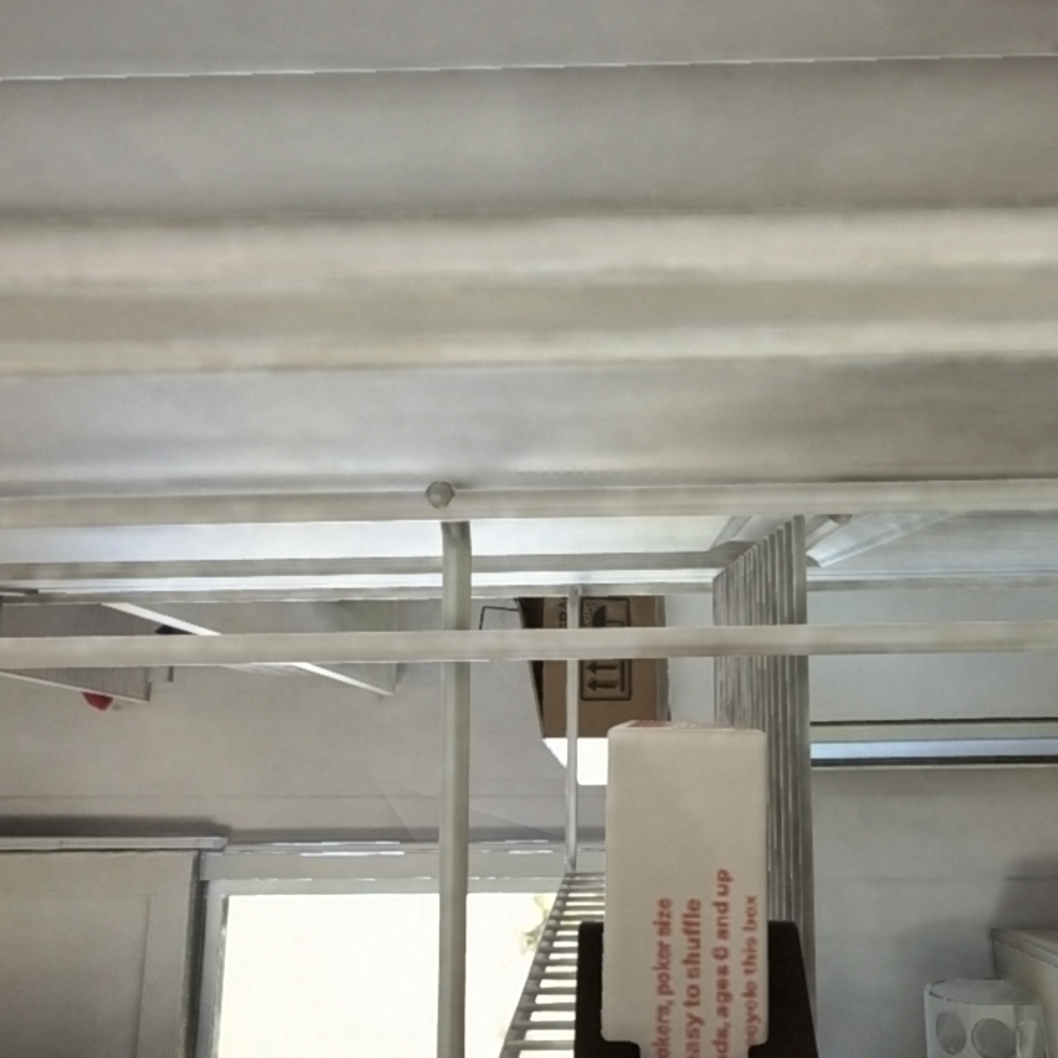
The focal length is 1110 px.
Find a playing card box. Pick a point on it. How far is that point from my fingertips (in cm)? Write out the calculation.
Where the fingertips would meet: at (688, 986), depth ≈ 13.1 cm
Playing card box: at (664, 936), depth ≈ 11.2 cm
Forward = object depth - fingertip depth = 11.2 - 13.1 = -1.9 cm
Right of the fingertips ≈ -0.3 cm
Down from the fingertips ≈ -1.3 cm
Straight-line distance = sqrt(forward^2 + right^2 + down^2) = sqrt((-1.9)^2 + (-0.3)^2 + (-1.3)^2) = 2.3 cm
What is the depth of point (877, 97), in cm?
6.8
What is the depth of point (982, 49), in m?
0.052
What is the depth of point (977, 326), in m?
0.095
